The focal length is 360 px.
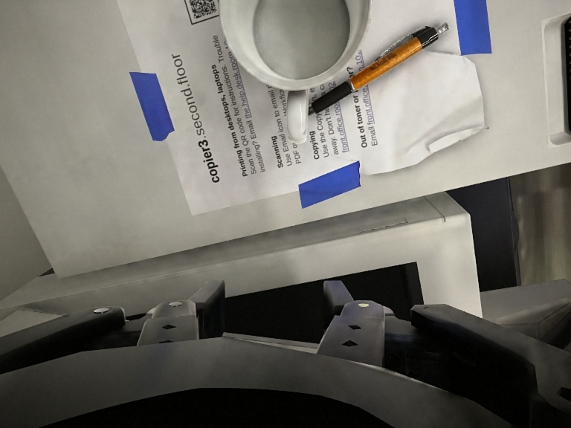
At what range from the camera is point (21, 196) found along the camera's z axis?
380mm

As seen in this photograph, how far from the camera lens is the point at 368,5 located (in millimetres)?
214

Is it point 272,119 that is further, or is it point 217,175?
point 217,175

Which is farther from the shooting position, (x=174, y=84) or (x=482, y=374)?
(x=174, y=84)

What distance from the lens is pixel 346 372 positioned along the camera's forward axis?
19mm

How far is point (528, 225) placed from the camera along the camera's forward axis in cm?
134.3

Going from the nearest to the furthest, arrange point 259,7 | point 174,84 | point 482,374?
point 482,374, point 259,7, point 174,84

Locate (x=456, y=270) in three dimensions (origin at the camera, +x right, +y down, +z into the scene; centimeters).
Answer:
(16.3, 5.3, 34.7)

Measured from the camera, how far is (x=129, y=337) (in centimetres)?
9.8

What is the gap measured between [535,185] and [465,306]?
1.192 metres

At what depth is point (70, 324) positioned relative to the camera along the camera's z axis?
9.0cm

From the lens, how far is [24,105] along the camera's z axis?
349mm

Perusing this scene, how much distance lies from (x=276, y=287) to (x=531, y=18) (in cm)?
31.9

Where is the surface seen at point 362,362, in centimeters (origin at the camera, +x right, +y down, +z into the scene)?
(1.3, 2.5, 6.1)

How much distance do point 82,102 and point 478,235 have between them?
0.511 m

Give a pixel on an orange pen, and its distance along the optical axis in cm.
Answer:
[413, 49], 29.2 cm

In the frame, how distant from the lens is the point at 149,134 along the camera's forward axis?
347 millimetres

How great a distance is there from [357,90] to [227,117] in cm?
12.0
